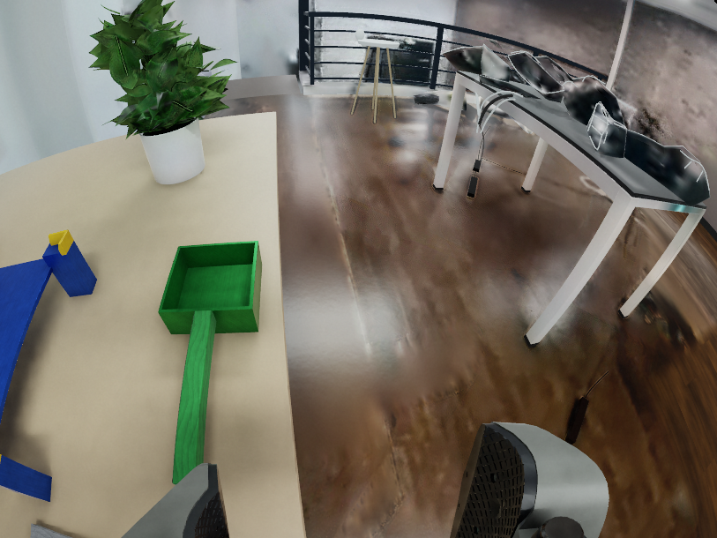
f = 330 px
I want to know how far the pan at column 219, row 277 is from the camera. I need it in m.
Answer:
0.31 m
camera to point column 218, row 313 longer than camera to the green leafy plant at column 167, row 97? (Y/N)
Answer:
N
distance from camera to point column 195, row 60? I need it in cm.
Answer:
31 cm
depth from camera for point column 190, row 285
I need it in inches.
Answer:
12 in
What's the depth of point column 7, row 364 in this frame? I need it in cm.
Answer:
15 cm
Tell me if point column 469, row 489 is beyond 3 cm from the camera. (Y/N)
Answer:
Y
